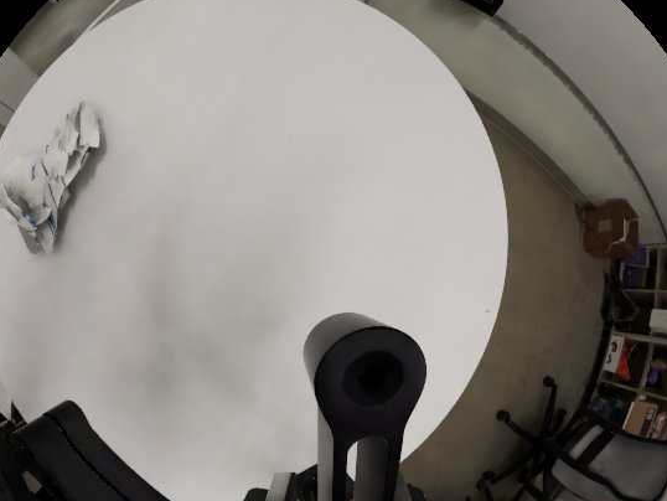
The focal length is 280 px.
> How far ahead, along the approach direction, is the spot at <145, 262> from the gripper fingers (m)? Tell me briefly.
The approach depth from the fingertips to the spot at <145, 262> is about 0.192 m.
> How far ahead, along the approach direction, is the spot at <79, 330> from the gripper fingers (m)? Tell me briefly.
The approach depth from the fingertips to the spot at <79, 330> is about 0.171 m.
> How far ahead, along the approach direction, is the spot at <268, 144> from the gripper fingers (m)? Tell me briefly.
The approach depth from the fingertips to the spot at <268, 144> is about 0.219 m.
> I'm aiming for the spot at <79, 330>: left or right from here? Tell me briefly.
Aligning the TCP with the spot at <79, 330> requires a shift to the left.
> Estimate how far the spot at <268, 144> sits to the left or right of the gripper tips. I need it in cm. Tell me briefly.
The lateral offset of the spot at <268, 144> from the gripper fingertips is 7.7 cm left.
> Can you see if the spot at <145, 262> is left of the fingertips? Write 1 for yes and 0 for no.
1
